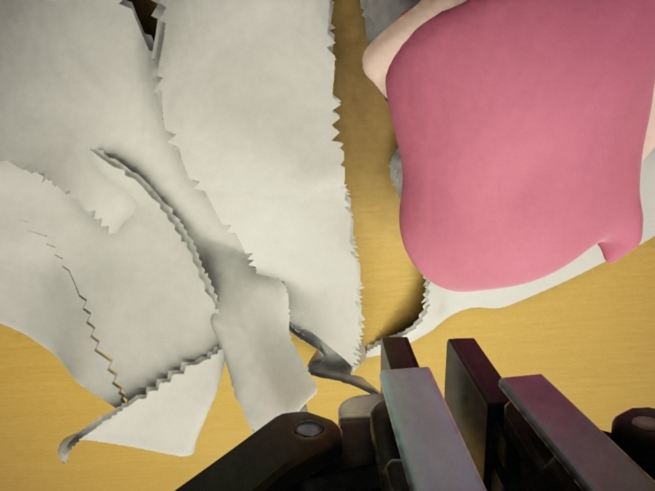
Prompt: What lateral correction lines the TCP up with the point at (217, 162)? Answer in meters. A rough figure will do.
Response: Left by 0.07 m.

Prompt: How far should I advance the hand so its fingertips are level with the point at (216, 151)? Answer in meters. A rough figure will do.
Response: Approximately 0.14 m.

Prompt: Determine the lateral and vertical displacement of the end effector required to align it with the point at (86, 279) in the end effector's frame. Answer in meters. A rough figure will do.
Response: Left by 0.15 m / down by 0.03 m.

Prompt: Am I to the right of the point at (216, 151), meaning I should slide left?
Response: Yes.

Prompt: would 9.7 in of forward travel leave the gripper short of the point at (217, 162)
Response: No.

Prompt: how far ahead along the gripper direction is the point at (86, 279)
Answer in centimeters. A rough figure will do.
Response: Approximately 19 cm.

